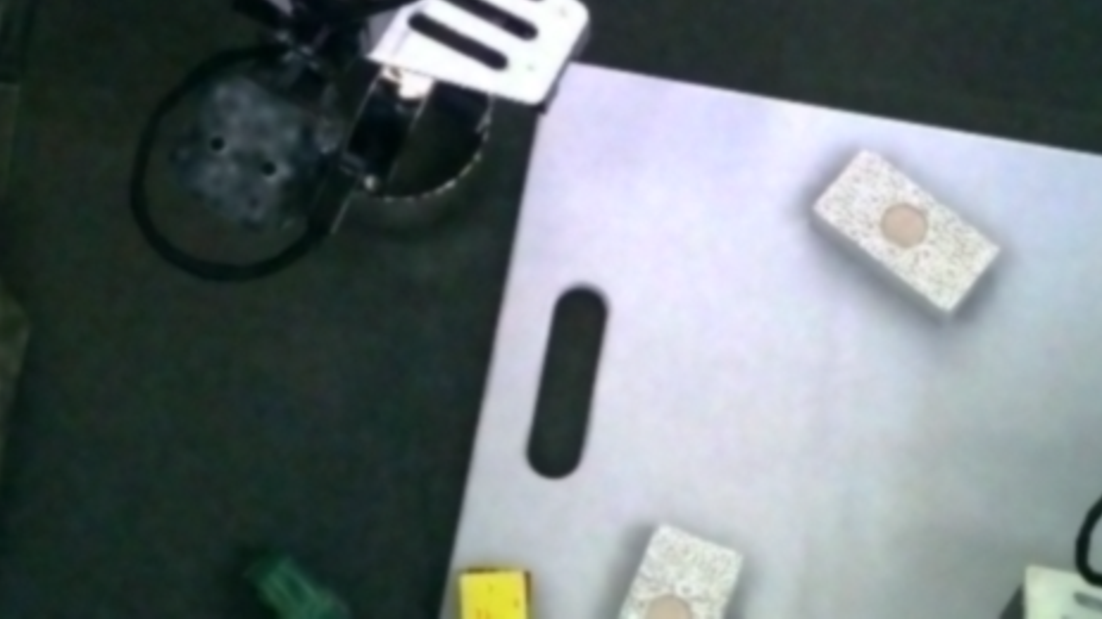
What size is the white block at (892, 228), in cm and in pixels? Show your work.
True size: about 7.2 cm
Edge pixels: (833, 183), (973, 290)
Size in the image = sqrt((973 - 833)^2 + (290 - 183)^2) = 176 px
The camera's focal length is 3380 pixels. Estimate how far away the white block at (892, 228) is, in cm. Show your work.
Depth = focal length * true size / size in the image = 3380 * 7.2 / 176 = 138.3 cm
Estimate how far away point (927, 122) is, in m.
1.420
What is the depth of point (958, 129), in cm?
141.9
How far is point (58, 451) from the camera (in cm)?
135.5
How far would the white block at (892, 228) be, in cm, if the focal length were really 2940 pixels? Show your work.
Depth = focal length * true size / size in the image = 2940 * 7.2 / 176 = 120.3 cm
